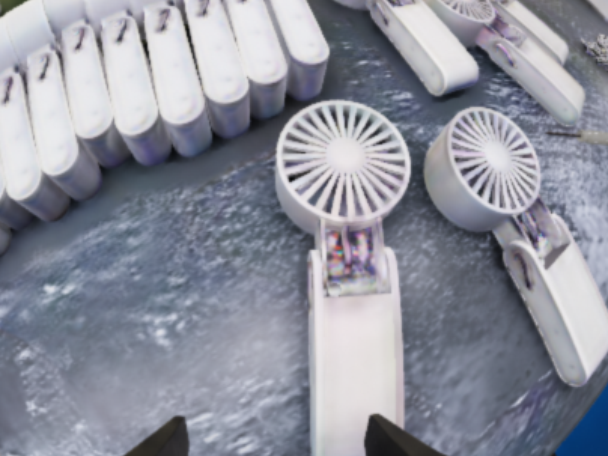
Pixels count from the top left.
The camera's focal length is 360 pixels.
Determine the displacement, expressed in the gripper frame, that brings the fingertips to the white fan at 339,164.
right 3.1 cm, up 7.6 cm and forward 8.3 cm

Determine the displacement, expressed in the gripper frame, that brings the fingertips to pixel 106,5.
left 11.5 cm, up 18.6 cm and forward 14.3 cm

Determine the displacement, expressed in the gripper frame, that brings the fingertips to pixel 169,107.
left 5.4 cm, up 10.5 cm and forward 10.1 cm

